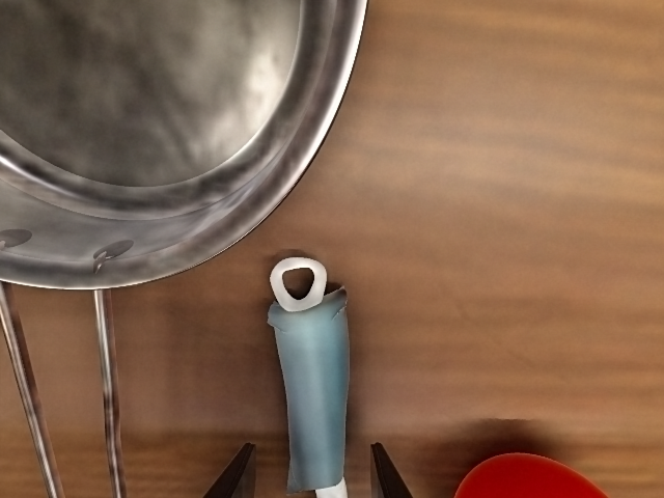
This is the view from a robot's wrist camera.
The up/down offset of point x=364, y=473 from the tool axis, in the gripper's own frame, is 0.6 inches down.
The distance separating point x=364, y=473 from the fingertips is 1.1 inches.
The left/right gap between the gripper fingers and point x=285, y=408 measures 0.3 inches to the left.
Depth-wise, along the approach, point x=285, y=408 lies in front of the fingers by 0.3 inches.
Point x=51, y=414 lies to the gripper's left.
